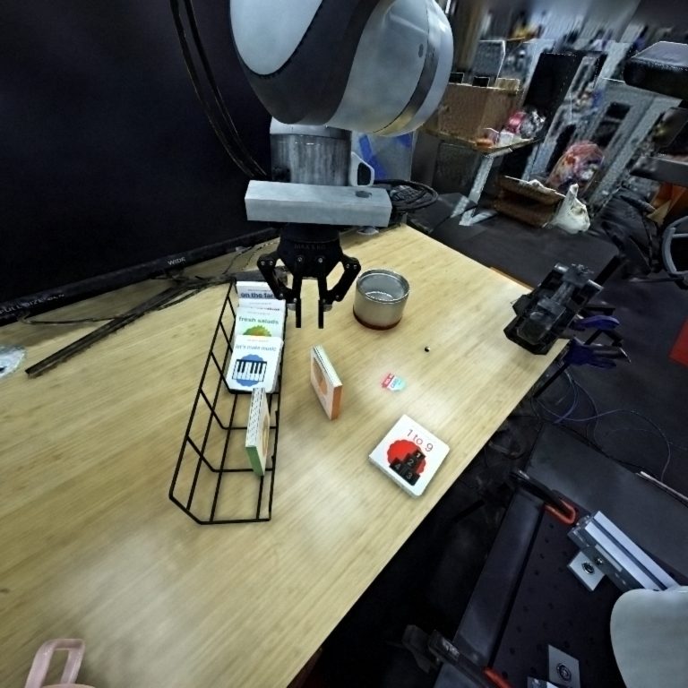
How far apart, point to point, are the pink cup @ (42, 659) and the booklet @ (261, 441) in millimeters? 243 mm
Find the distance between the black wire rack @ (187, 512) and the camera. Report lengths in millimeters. 351 mm
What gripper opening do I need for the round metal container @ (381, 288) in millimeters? 110 mm
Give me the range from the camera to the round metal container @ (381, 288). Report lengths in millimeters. 712 mm
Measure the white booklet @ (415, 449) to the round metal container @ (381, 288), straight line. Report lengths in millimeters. 382 mm
